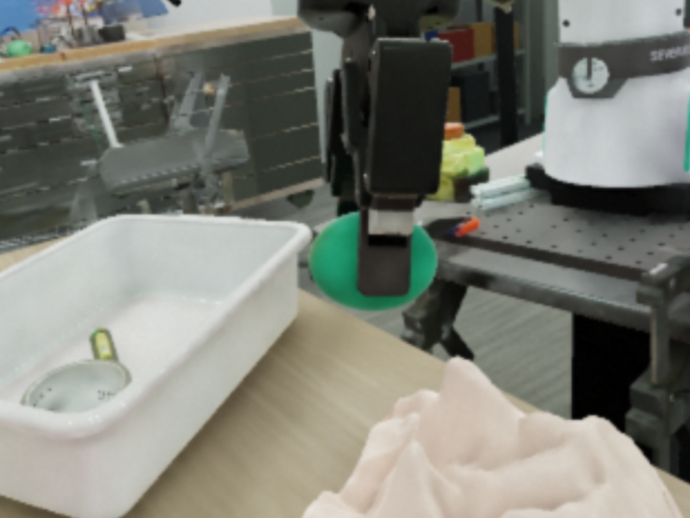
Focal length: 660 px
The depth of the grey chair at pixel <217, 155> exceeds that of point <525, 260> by 136.1 cm.
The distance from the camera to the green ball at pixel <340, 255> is 29.4 cm.
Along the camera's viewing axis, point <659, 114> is 66.1 cm out.
